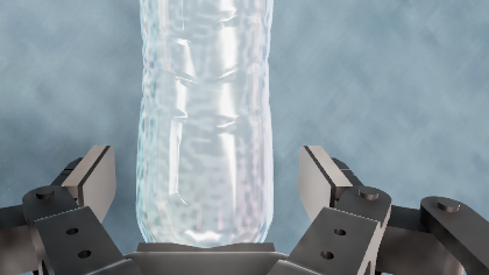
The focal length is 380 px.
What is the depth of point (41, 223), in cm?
8.3
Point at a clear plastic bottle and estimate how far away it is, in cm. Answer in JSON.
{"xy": [210, 72], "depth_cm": 12.8}
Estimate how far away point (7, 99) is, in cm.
17.8
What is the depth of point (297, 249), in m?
0.074
